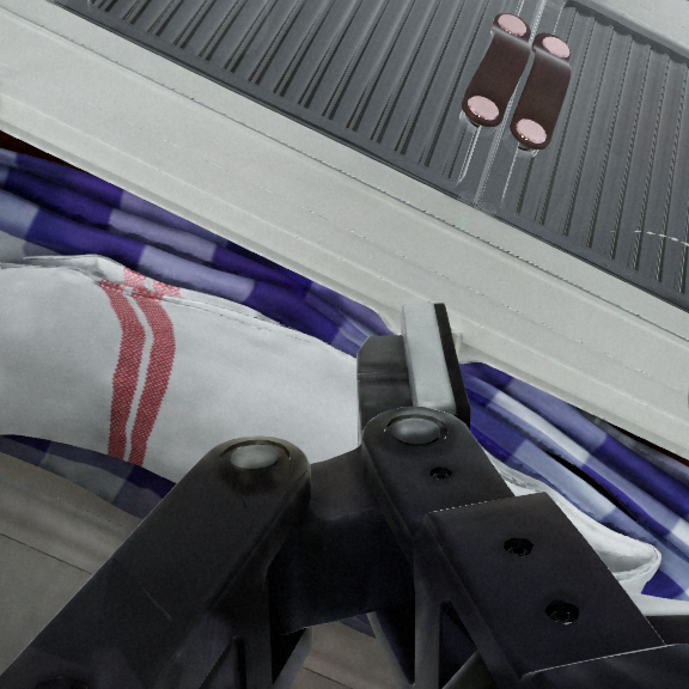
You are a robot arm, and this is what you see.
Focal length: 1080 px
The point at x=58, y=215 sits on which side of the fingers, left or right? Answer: Left.
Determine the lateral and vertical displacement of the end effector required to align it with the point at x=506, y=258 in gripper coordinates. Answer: Right 3.7 cm and down 7.7 cm.
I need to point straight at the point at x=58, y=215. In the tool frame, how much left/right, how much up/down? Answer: Left 14.1 cm and down 5.5 cm.
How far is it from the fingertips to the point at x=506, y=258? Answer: Approx. 27.6 cm.
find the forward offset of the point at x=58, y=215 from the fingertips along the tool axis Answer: Approx. 25.7 cm.
